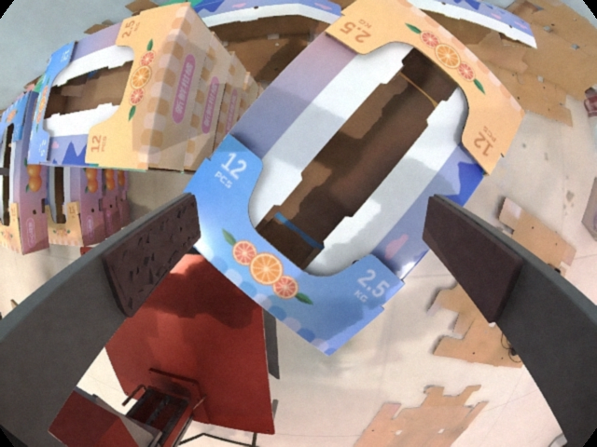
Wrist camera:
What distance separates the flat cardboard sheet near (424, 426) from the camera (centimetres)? 78.2 centimeters or so.
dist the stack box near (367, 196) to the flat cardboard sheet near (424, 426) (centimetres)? I'd say 118.9 centimeters.
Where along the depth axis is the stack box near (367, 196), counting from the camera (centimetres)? About 32.8 centimeters from the camera.
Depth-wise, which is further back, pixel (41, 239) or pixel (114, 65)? Pixel (41, 239) is the farther one.
